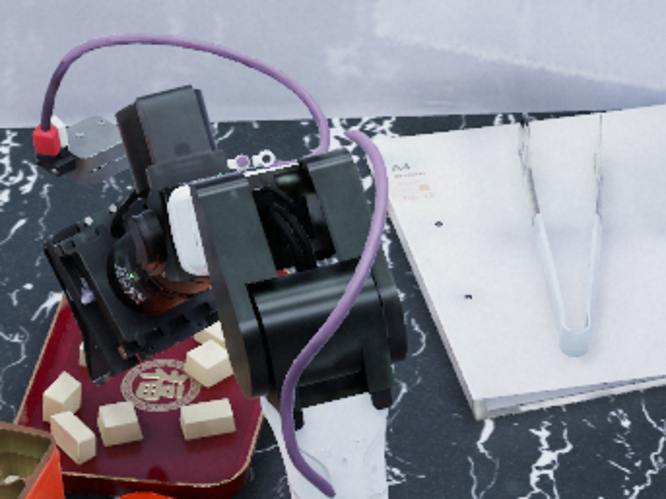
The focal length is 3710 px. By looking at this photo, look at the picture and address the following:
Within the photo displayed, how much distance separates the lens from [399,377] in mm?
2579

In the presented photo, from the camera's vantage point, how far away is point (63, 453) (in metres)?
2.53

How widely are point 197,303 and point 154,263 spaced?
0.17 m

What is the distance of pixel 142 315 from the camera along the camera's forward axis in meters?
2.42

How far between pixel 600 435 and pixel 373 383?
0.52 metres

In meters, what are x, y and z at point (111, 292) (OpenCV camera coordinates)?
(-0.144, 0.028, 2.413)

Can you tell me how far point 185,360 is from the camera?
259.9 cm

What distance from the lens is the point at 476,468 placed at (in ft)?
8.21

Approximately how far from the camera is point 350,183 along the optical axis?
2.05 metres

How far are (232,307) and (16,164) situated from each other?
2.628 ft

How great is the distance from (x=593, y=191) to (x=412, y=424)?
277mm

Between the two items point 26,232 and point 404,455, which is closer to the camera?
point 404,455

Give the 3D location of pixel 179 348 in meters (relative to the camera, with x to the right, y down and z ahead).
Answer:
(-0.108, 0.070, 2.609)

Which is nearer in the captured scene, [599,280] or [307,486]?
[307,486]

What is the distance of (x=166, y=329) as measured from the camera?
2.42 metres

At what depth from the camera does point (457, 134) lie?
109.10 inches

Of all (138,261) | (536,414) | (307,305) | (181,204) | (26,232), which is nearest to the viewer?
(307,305)
